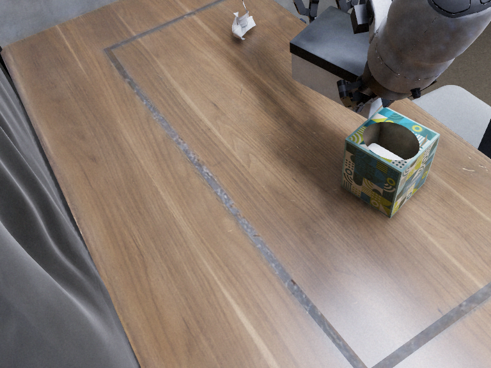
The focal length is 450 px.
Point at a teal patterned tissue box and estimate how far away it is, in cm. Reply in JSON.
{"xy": [393, 177], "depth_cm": 73.3}
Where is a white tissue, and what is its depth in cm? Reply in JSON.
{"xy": [240, 30], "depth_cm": 116.5}
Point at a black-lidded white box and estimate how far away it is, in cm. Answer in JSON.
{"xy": [308, 71], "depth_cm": 75.5}
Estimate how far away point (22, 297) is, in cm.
31.0
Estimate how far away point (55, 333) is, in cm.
34.7
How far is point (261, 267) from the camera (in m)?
0.782
